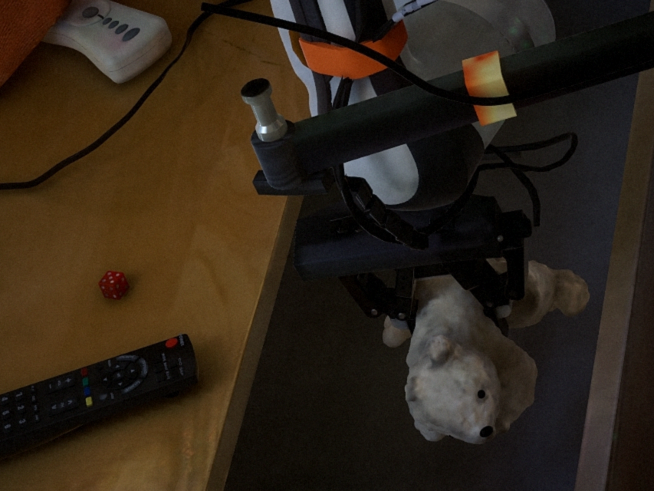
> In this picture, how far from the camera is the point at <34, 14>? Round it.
2.4 meters.
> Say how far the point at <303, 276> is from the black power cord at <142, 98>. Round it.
0.3 meters.
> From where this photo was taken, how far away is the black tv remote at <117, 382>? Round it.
2.1 meters.
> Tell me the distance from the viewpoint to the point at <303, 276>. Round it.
2.1 meters.
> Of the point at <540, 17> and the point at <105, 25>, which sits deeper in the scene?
The point at <105, 25>.
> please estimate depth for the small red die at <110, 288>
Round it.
2.2 meters.
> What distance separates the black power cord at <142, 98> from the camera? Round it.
2.3 meters.
